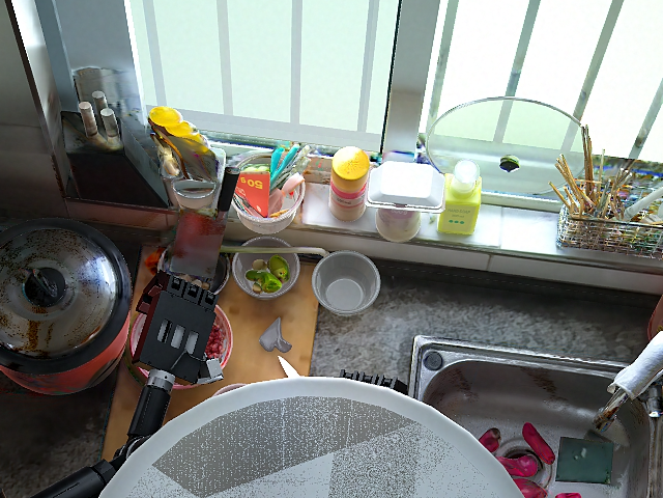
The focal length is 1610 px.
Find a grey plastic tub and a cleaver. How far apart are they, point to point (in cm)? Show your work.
Grey plastic tub: at (354, 286), depth ≈ 298.3 cm
Cleaver: at (194, 247), depth ≈ 290.4 cm
Gap across the image ≈ 30.1 cm
Depth gap = 298.3 − 290.4 = 7.9 cm
Straight-line distance = √(gap across the image² + depth gap²) = √(30.1² + 7.9²) = 31.1 cm
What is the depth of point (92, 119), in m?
2.660
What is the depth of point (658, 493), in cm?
284.6
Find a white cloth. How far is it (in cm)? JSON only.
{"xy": [631, 384], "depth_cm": 252.6}
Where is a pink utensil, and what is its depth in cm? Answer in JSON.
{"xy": [286, 190], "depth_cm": 282.5}
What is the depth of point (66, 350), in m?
2.682
